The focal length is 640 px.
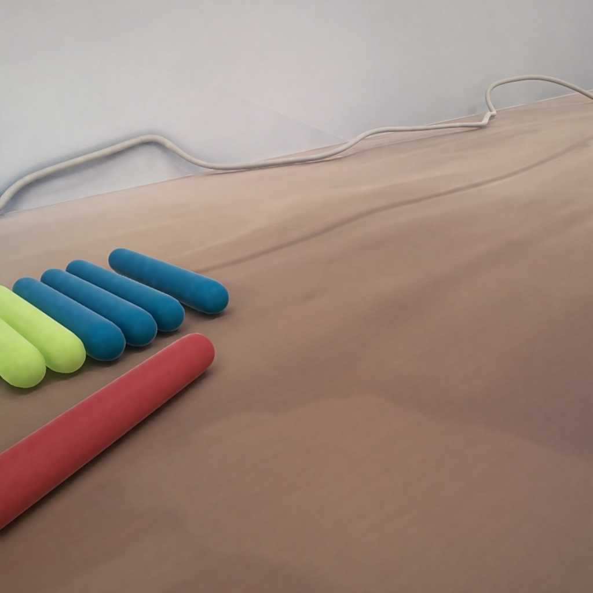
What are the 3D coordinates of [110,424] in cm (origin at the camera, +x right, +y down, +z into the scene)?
(-4.8, 3.3, 16.5)

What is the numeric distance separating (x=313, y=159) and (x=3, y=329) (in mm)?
455

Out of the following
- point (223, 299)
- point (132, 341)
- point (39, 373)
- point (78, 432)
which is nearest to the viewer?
point (78, 432)

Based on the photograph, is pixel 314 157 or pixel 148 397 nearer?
pixel 148 397

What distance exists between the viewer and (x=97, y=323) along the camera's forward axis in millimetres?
222

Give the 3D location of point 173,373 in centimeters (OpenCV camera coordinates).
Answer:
(-3.6, 2.2, 18.7)

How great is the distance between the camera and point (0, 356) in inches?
8.23

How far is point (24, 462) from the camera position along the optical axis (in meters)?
0.145

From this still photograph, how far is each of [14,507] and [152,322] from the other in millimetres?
98

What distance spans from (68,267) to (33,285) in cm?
3.4

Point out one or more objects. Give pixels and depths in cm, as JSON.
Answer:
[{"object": "white power cord", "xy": [575, 87], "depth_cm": 89.7}, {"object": "red grip", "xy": [50, 461], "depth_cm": 14.9}]

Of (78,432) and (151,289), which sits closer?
(78,432)

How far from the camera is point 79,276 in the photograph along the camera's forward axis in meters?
0.296

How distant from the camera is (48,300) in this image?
0.838 ft

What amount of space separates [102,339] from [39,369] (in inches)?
0.85

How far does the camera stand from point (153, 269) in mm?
285

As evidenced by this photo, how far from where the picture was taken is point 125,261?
1.011ft

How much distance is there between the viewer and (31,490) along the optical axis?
14.4 cm
